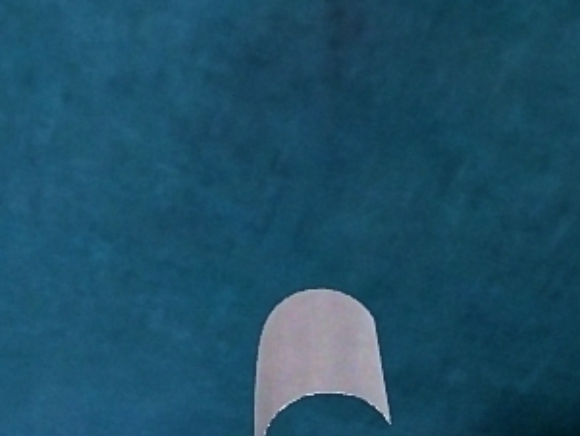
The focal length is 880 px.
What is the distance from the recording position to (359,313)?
118 mm

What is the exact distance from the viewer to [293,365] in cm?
10.8

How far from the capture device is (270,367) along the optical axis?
0.370 ft

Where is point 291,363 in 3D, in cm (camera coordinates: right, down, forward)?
(0.0, 1.8, 10.9)

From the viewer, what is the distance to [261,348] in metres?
0.121

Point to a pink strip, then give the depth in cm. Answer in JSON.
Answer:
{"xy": [326, 340], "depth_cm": 11.0}

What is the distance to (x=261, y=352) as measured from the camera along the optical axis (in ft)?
0.396

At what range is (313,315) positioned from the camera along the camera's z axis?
0.114 metres

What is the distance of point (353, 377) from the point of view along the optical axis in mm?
106

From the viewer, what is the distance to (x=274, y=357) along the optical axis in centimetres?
11.3
